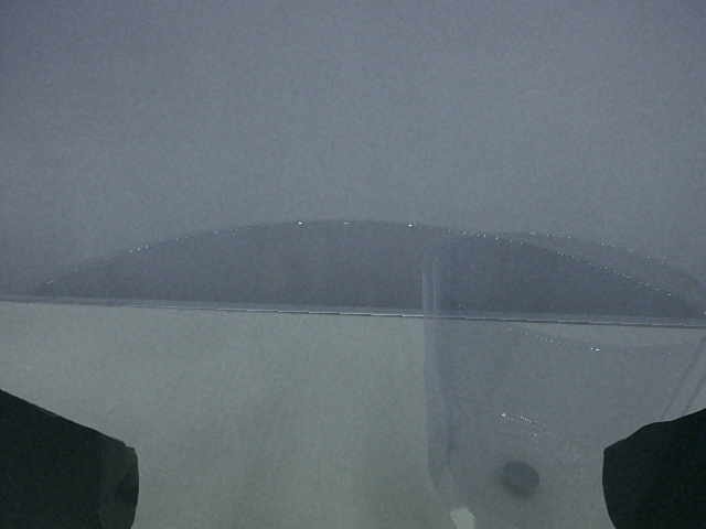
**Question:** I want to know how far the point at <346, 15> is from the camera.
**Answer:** around 24.7 cm

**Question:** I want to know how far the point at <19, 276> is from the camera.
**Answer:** around 32.8 cm

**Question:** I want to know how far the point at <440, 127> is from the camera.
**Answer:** around 26.8 cm

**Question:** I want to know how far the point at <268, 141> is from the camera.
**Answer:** around 27.7 cm

